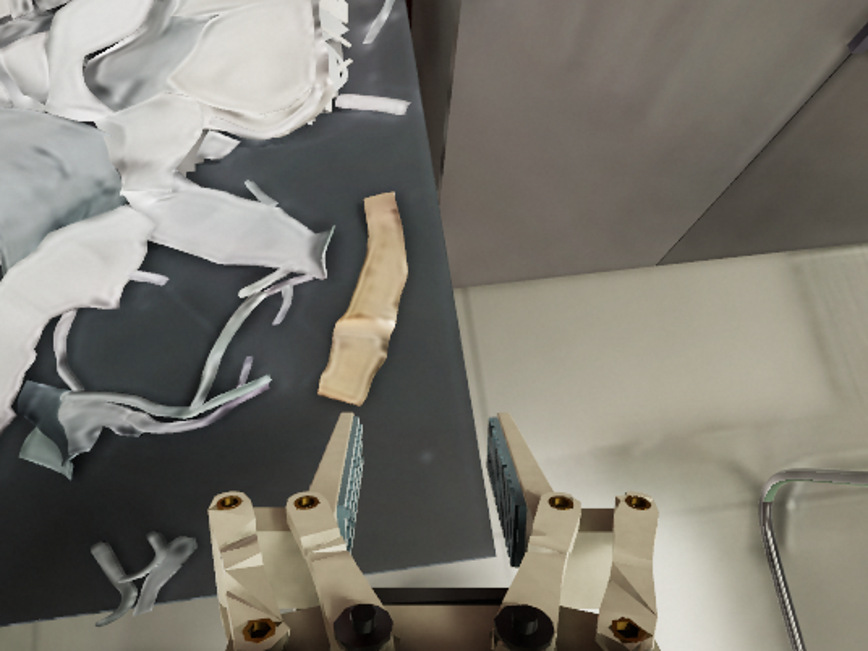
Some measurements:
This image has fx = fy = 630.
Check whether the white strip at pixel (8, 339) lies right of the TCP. no
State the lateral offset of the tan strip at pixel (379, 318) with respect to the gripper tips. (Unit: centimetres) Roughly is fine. 2 cm left, roughly.
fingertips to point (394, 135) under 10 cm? no
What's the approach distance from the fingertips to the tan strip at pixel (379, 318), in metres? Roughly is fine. About 0.18 m along the axis.
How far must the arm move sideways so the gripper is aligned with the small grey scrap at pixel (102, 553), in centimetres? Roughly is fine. It comes to 17 cm left.
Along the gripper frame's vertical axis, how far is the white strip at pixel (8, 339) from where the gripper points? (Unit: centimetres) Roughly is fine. Move the gripper 2 cm down.
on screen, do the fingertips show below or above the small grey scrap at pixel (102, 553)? In the frame, the fingertips are above the small grey scrap at pixel (102, 553).
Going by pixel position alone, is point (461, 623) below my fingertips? Yes.
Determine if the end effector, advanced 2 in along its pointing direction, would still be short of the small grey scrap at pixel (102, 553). yes
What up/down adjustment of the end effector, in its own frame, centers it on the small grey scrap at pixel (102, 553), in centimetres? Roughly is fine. Move 12 cm down.
